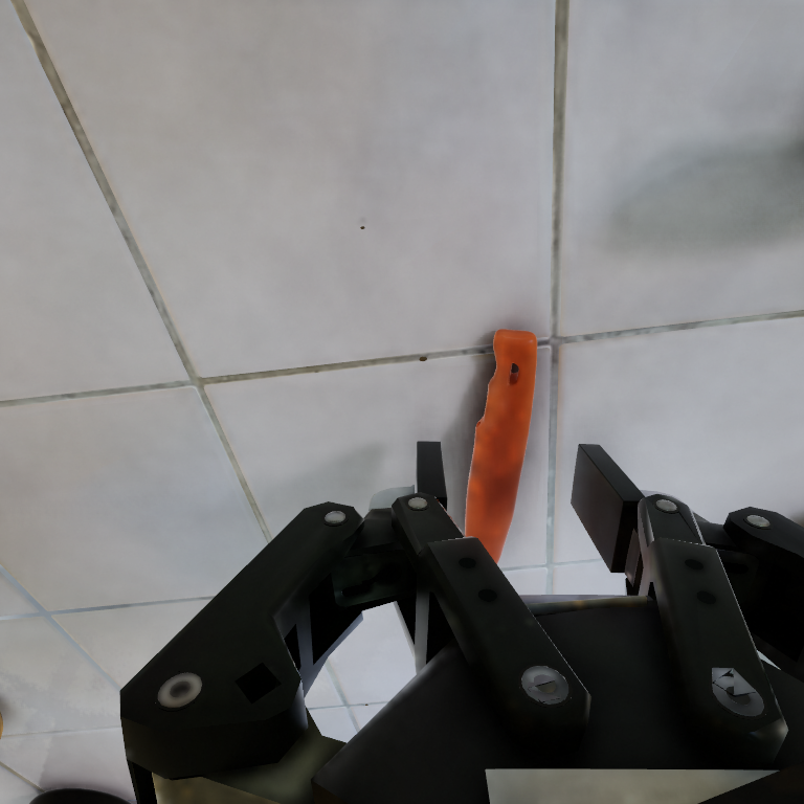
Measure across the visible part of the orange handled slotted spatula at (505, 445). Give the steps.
True span ~ 1.7 cm
Endpoints: (474, 441), (525, 449)
Span in the image = sqrt((525 - 474)**2 + (449 - 441)**2) = 52 px
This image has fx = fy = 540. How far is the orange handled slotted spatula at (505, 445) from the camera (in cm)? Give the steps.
Depth = focal length * true span / span in the image = 540 * 1.7 / 52 = 17.7 cm
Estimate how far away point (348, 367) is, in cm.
16.7
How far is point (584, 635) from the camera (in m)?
0.09
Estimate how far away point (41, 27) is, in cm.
11.3
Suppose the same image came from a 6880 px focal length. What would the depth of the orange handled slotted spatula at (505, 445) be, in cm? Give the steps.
Depth = focal length * true span / span in the image = 6880 * 1.7 / 52 = 224.9 cm
